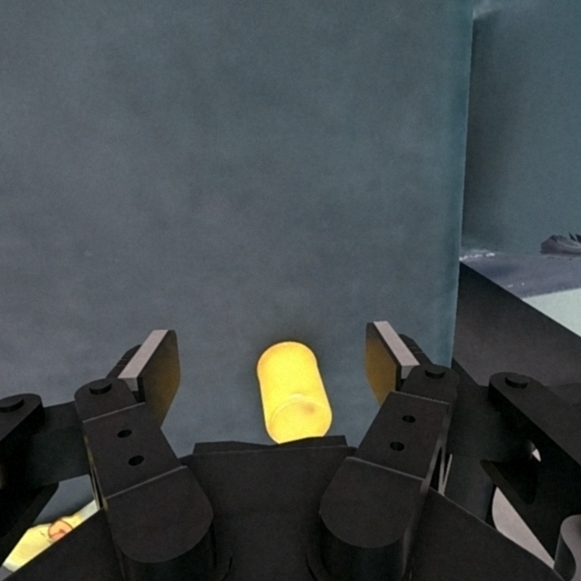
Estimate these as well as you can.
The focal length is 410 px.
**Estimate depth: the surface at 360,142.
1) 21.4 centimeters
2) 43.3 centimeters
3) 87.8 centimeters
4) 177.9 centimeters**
1)

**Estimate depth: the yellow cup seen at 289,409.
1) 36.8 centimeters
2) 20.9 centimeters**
2)

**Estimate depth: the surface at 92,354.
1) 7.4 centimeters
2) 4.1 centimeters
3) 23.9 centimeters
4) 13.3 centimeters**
3)

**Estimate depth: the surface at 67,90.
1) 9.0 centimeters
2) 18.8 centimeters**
2)

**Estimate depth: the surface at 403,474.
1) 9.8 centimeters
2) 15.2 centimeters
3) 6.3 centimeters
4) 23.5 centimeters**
3)

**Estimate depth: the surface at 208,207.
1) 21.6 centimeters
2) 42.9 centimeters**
1)

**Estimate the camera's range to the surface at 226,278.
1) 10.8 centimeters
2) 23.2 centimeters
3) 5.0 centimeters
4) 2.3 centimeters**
2)

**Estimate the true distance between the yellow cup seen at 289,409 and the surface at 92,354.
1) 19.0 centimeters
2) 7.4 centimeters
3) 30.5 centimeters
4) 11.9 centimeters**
4)

